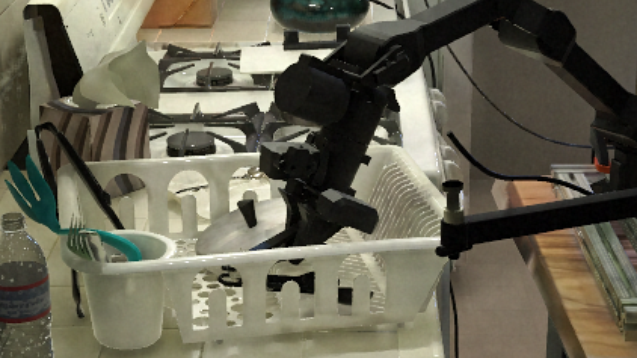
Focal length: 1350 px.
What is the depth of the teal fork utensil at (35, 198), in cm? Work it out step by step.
True size ≈ 9.5 cm
Edge pixels: (12, 161), (58, 235)
Size in the image = √((58 - 12)² + (235 - 161)²) = 87 px
Depth = focal length · true size / size in the image = 1350 · 9.5 / 87 = 147.4 cm
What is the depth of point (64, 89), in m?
2.070
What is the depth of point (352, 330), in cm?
151.1
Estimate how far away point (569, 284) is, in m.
1.700
